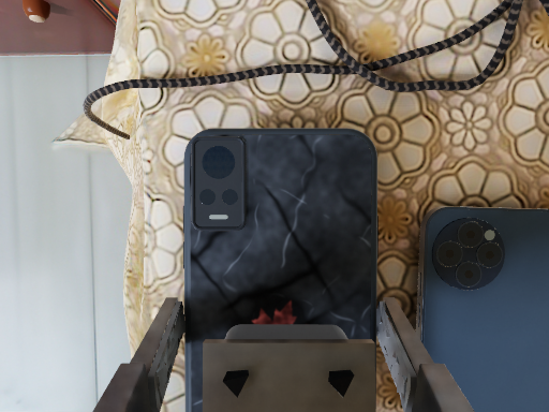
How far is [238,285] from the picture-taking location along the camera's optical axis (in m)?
0.150

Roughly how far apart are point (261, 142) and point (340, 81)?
2.23 inches

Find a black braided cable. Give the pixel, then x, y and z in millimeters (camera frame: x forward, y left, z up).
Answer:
[439, 85], at (168, -70, 51)

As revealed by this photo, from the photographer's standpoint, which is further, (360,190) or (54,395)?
(54,395)

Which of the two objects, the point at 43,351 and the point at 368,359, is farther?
the point at 43,351

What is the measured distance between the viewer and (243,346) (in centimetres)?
6.2

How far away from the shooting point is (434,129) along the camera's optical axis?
180 millimetres

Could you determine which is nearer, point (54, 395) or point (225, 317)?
point (225, 317)

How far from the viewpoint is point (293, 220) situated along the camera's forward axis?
14.9cm

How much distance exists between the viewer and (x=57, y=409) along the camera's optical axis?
0.671 m

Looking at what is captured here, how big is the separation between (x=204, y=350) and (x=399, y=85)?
0.145 m

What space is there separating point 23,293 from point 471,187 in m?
0.721

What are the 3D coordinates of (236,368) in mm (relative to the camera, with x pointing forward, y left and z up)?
(62, 6, -25)

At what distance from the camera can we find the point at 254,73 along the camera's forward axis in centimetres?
17.3

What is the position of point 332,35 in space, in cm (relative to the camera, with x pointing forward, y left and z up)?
(17.0, -2.5, 7.3)

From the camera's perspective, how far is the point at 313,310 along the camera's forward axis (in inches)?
5.91

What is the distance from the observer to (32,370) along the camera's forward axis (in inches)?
26.32

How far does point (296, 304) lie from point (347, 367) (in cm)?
8.9
